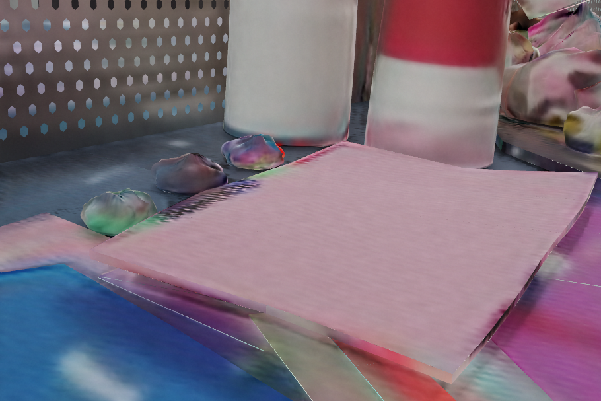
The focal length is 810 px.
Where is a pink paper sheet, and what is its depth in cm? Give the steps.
Pixel: (428, 291)
Opposite edges: (126, 229), (532, 279)
Span in pixels = √((532 − 126)² + (279 − 229)²) = 409 px
True span ≈ 12.6 cm
Distance from the camera = focal length × true span / span in pixels = 810 × 12.6 / 409 = 25.0 cm
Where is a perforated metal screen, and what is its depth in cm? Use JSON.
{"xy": [30, 145], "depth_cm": 38.5}
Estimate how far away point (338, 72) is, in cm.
44.6
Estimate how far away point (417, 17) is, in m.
0.404
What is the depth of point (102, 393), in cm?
17.9
